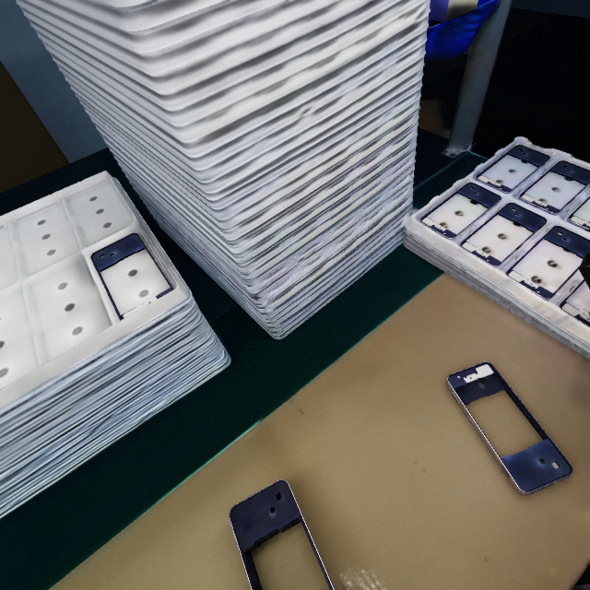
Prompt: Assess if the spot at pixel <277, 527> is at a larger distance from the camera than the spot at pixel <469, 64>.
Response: No

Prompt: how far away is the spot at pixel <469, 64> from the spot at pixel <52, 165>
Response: About 127.5 centimeters

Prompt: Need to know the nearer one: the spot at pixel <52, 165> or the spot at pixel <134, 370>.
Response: The spot at pixel <134, 370>

